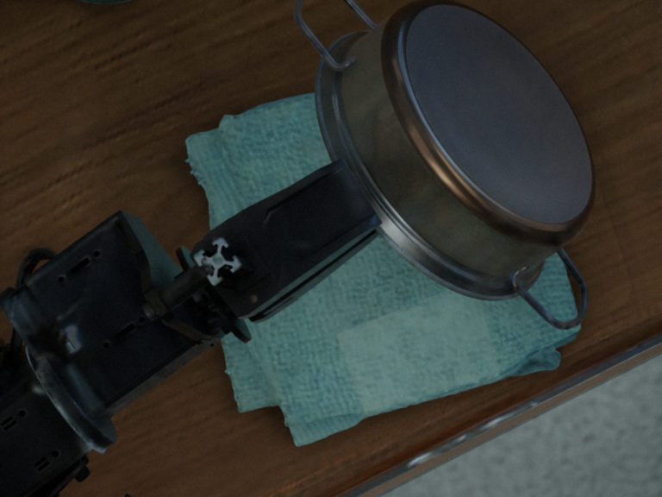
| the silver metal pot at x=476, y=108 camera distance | 79.2cm |
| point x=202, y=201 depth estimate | 88.5cm |
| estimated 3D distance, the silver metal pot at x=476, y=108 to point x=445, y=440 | 13.8cm |
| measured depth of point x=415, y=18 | 79.5cm |
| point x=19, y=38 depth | 89.6cm |
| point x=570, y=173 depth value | 81.1cm |
